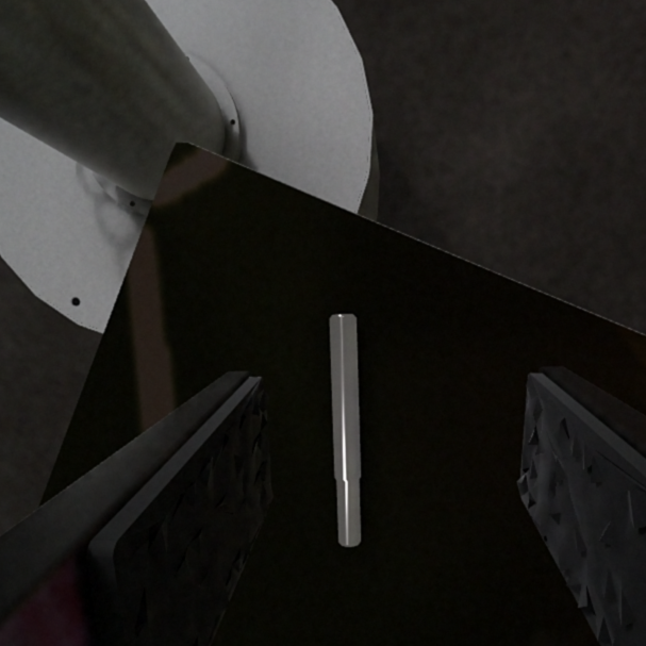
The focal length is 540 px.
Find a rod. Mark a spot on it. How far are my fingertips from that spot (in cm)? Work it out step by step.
Where the fingertips would meet: at (395, 438), depth ≈ 9.1 cm
Rod: at (342, 380), depth ≈ 19.0 cm
Forward = object depth − fingertip depth = 19.0 − 9.1 = 9.9 cm
Right of the fingertips ≈ -1.5 cm
Down from the fingertips ≈ -1.2 cm
Distance = √(forward² + right² + down²) = √(9.9² + (-1.5)² + (-1.2)²) = 10.1 cm
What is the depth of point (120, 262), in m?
0.670
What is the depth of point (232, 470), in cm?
6.8
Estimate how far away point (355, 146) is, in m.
0.645
